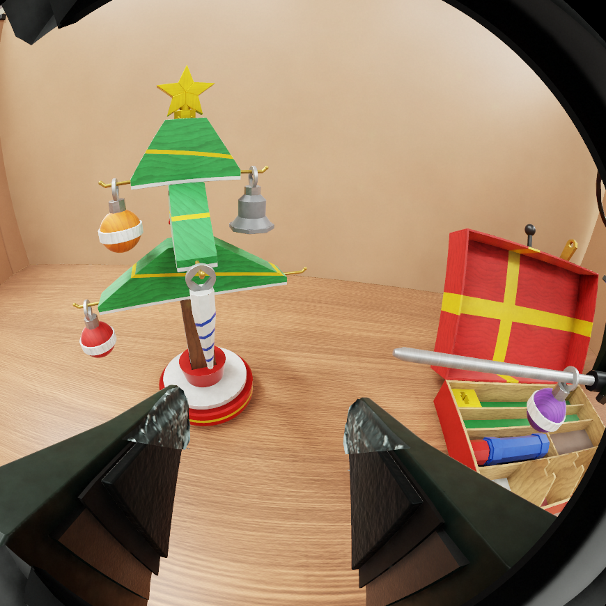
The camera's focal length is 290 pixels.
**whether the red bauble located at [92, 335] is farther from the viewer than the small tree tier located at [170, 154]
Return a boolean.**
true

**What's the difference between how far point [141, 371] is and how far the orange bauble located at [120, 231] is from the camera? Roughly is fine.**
15 centimeters

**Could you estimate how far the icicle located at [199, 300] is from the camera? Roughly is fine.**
17 centimeters

